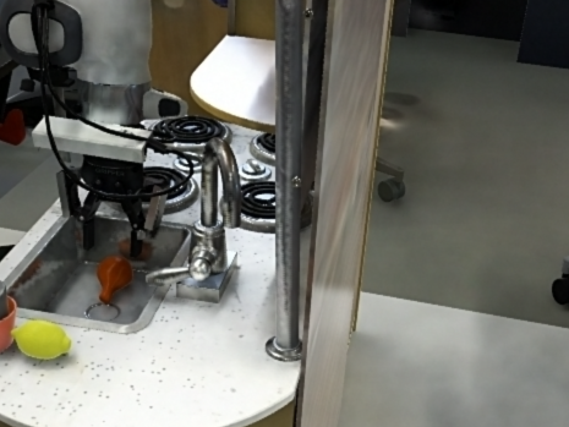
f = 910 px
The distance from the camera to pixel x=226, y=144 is 0.95 metres.
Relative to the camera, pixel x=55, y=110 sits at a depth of 1.44 metres.
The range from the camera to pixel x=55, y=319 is 0.99 metres.
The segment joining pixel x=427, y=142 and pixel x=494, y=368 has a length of 1.18 metres.
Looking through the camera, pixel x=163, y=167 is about 1.30 metres away.
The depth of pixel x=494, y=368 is 1.88 metres.
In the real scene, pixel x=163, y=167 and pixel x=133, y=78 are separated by 0.25 metres, point to point.
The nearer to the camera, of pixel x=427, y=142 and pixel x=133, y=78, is pixel x=133, y=78.
